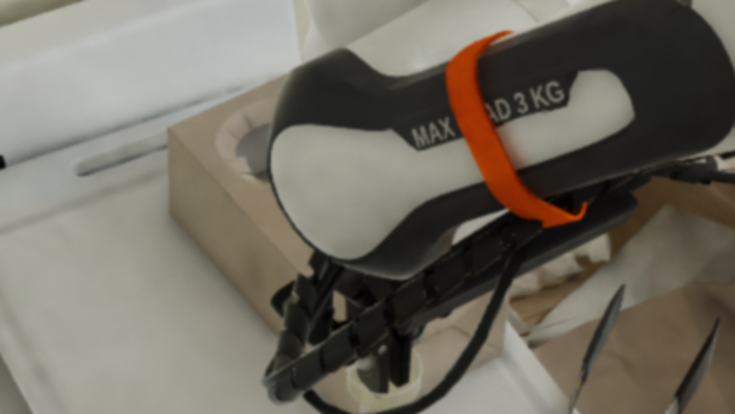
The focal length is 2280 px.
What distance is point [634, 144] from the camera at? Tell me briefly. -> Relative to the camera, point [634, 144] sits at a depth of 2.7 feet.
Point [370, 30] vs point [106, 166]: is the first one nearer the camera? Yes or no? -> yes
What's the length of the vector from point [659, 259] to point [83, 163]? Tell me briefly. -> The actual distance between point [659, 259] and point [83, 163] is close to 1.5 feet.
Which is further into the scene, point [621, 6] or point [659, 259]? Tell me briefly. -> Out of point [621, 6] and point [659, 259], the one further from the camera is point [659, 259].
So is point [83, 163] further from the camera than 10 feet, would you say? Yes or no? -> no
Camera-to-point [685, 295] range? Tell me briefly. -> The estimated depth of point [685, 295] from the camera is 5.0 feet.
